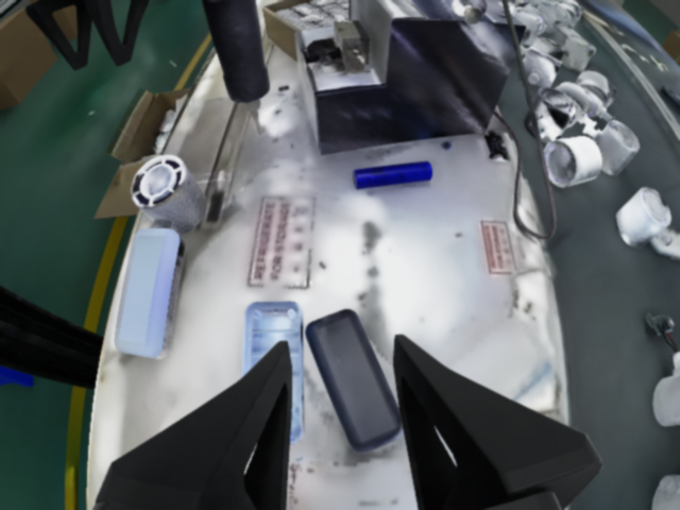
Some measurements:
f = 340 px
As far as I can tell, the dark grey case near (356, 408) is 0.22 m from the camera.
The z-distance from the camera to the light blue cover near (152, 244) is 0.24 m.
The point at (114, 191) has a depth from the camera of 0.81 m.
The range offset of the point at (37, 342) beyond the dark grey box near (398, 80) is 0.08 m.
In the comparison between the point at (608, 88) and the point at (251, 469), the closer to the camera is the point at (251, 469).
Of the point at (299, 13) and the point at (417, 166), the camera is farther from the point at (299, 13).
